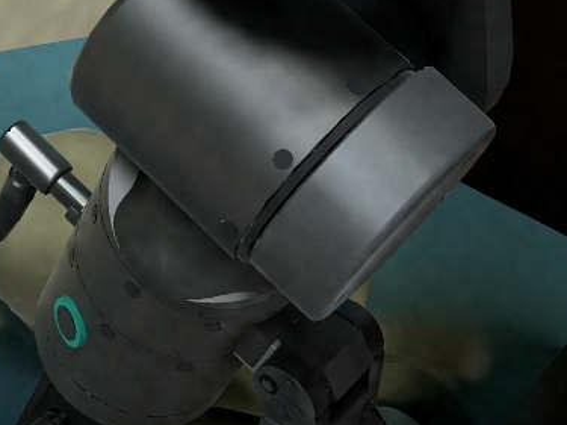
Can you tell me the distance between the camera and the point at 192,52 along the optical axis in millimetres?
389

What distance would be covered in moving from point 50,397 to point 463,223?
339 millimetres

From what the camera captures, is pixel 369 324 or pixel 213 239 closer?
pixel 213 239

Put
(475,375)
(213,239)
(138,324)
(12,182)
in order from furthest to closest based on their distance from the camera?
(475,375), (12,182), (138,324), (213,239)

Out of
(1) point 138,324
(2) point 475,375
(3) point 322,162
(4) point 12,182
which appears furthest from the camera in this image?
(2) point 475,375

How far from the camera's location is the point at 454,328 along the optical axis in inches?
31.05

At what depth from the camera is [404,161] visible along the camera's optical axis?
15.02 inches

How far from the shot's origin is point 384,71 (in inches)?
15.58

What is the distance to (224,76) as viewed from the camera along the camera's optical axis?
0.388 m

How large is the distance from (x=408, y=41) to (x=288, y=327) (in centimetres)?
7.9

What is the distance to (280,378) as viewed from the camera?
44.7 centimetres

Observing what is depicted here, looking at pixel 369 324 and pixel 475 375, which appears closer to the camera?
pixel 369 324

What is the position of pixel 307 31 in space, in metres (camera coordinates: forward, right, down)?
(0.393, 0.005, -0.039)

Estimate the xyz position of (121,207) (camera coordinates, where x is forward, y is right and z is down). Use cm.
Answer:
(43.5, -3.8, -0.1)

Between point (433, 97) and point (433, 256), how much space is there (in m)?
0.413

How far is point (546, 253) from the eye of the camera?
32.56 inches

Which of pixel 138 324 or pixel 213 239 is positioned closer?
pixel 213 239

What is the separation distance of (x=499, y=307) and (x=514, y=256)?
0.093 ft

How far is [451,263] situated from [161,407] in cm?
34.0

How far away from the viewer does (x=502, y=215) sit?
826mm

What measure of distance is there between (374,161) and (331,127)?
1.2 cm

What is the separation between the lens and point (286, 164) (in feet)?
1.264

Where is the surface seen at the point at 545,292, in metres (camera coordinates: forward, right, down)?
(0.817, 0.116, 0.035)
